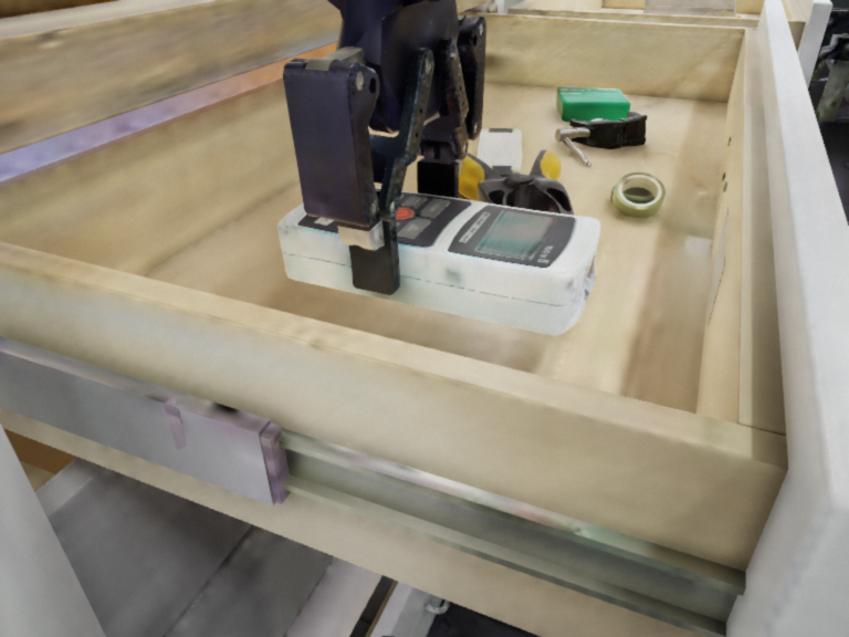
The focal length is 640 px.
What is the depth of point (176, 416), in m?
0.22
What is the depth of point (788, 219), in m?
0.23
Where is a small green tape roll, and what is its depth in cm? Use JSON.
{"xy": [643, 211], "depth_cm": 45.6}
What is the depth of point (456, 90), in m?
0.28
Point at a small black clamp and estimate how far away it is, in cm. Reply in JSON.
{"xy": [624, 136], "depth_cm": 59.5}
